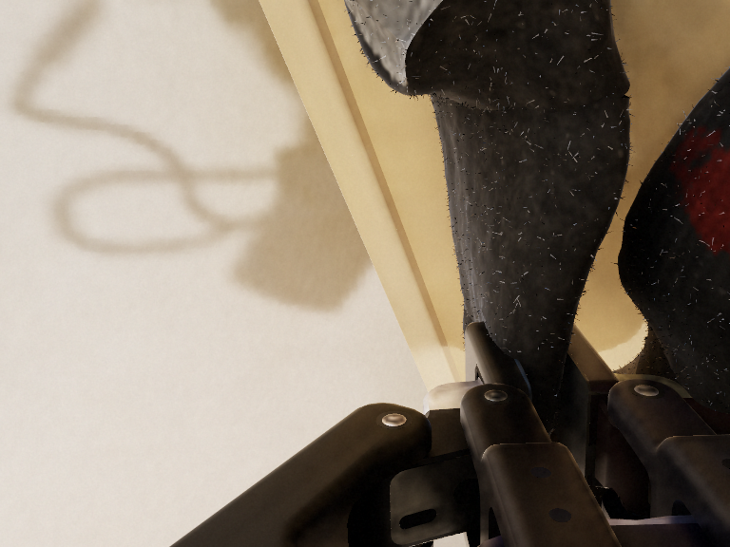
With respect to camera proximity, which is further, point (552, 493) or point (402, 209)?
point (402, 209)

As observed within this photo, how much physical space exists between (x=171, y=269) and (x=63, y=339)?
0.185ft

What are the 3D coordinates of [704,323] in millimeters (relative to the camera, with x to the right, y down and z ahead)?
(64, 9, 136)

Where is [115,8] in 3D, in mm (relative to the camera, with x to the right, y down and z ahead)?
(-93, -99, 271)

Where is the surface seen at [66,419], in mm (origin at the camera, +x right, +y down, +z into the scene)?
(-118, 58, 286)

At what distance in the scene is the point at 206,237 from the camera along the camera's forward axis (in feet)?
1.084

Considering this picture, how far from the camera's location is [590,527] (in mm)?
82

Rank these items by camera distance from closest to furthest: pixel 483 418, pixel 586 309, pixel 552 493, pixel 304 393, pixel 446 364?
pixel 552 493, pixel 483 418, pixel 586 309, pixel 446 364, pixel 304 393

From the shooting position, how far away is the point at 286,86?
0.356 meters

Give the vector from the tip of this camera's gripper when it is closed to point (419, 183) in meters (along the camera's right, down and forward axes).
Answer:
(-0.018, -0.049, 0.064)

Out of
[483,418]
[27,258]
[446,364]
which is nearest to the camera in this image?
[483,418]

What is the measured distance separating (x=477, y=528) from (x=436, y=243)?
139 mm

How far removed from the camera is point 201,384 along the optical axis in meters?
0.345

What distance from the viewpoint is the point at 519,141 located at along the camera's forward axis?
0.451 ft

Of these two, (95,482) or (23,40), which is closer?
(23,40)

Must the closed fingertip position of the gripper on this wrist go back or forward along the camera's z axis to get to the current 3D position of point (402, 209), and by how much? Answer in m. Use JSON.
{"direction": "forward", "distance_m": 0.078}

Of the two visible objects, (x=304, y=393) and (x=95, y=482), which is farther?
(x=304, y=393)

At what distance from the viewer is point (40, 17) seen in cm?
24.8

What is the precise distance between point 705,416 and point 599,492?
54mm

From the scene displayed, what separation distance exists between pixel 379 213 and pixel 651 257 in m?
0.117

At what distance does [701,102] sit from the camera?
13.4 cm

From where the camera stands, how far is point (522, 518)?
3.30 inches

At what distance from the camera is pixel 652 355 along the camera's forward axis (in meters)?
0.178

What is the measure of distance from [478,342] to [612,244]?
3.00 inches

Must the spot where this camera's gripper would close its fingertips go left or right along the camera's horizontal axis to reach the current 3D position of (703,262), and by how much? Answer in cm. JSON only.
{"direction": "right", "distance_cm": 2.5}

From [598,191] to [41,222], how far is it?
208 mm

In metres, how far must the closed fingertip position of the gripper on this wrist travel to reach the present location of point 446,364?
0.128
